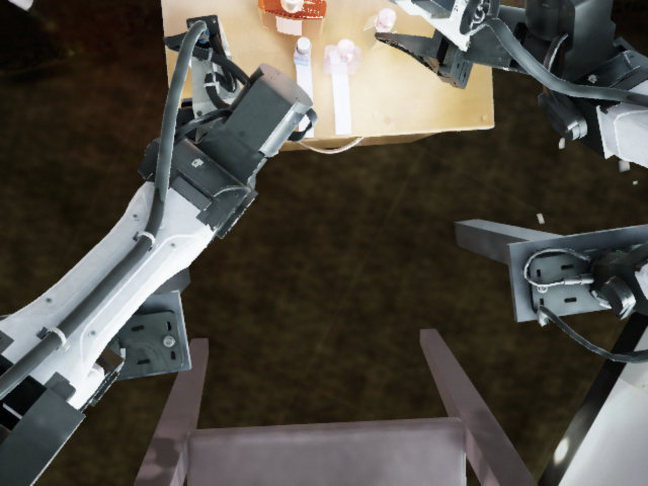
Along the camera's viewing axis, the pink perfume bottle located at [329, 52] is 0.715 metres out.
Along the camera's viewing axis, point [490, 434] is 1.012 metres out.
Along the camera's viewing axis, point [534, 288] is 0.805 metres out.
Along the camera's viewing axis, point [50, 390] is 0.378 metres out.
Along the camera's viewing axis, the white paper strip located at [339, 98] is 0.791 metres out.
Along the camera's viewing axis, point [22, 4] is 1.326 metres out.
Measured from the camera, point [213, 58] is 0.620 metres away.
